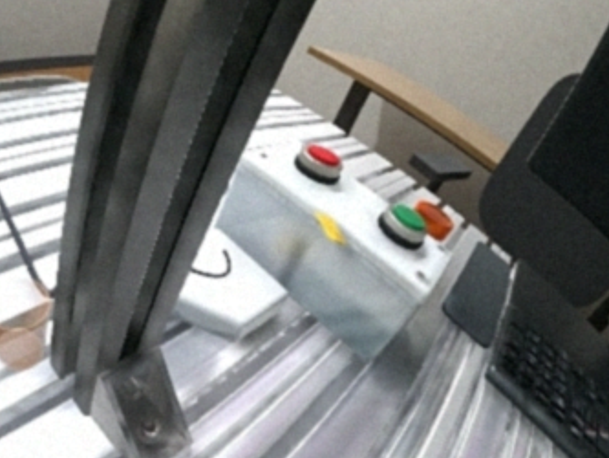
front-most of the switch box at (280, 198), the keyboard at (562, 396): switch box
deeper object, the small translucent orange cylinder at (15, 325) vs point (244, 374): point (244, 374)
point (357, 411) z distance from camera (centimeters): 21.6
